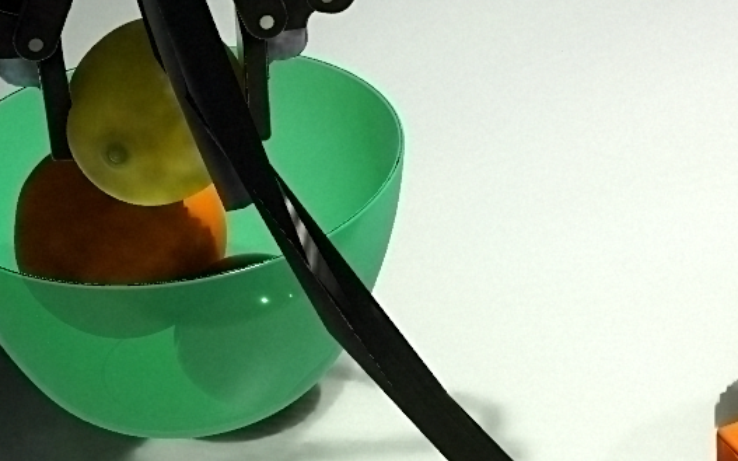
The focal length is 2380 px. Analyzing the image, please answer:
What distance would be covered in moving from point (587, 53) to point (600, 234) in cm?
14.1

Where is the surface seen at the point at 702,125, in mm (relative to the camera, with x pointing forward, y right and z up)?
(922, 129, 41)

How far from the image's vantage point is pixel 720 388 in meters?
0.774

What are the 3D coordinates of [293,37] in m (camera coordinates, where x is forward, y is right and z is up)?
(0.699, -0.022, 0.057)

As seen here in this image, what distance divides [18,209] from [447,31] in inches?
11.00

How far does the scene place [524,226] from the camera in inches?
34.17

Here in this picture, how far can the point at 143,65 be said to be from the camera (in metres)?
0.689

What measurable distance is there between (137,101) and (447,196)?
0.747 feet

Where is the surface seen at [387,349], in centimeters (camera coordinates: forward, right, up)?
(37.6, 0.3, -1.9)

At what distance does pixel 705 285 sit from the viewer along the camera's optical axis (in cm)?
82.6

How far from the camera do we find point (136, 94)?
68.5 centimetres

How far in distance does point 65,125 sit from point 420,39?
324mm

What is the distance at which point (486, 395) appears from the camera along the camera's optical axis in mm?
780

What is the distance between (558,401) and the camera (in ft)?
2.540

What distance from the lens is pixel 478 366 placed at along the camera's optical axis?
794 millimetres

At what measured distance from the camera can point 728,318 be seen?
2.650 ft
